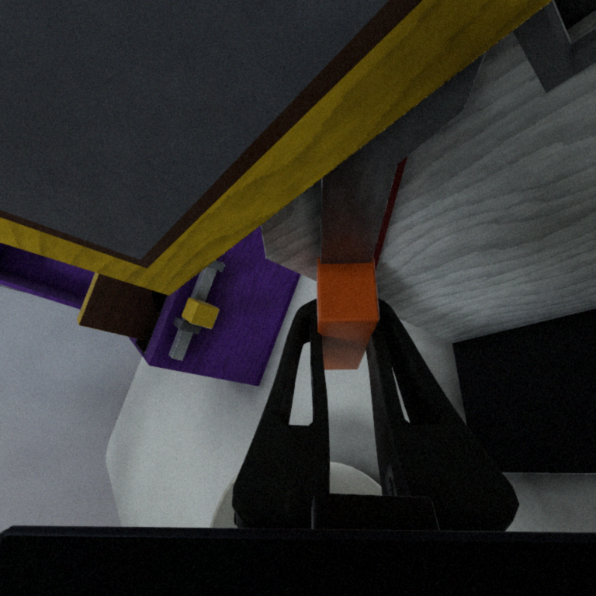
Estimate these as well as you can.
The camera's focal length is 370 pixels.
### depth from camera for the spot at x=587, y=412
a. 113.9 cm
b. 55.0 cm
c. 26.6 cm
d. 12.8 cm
d. 12.8 cm

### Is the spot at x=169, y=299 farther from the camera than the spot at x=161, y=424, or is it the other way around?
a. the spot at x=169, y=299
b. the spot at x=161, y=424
b. the spot at x=161, y=424

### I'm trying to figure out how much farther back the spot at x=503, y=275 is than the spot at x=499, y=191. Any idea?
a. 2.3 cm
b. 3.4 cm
b. 3.4 cm

